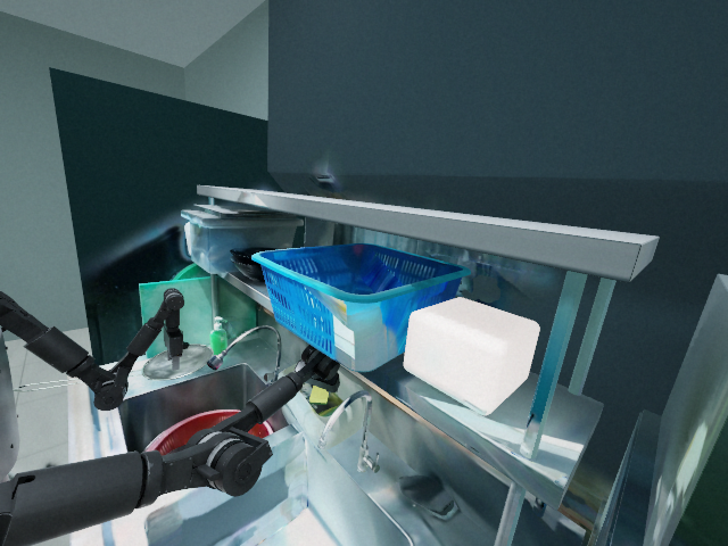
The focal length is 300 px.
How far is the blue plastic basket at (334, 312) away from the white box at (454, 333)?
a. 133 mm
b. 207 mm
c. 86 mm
b
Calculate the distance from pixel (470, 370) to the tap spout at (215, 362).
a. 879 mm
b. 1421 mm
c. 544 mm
a
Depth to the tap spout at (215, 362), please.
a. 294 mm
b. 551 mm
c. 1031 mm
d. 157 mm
c
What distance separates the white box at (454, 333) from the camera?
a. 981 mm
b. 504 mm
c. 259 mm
b
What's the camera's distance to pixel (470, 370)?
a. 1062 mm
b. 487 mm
b
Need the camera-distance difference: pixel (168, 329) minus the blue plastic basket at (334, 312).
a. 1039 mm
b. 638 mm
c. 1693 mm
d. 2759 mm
b
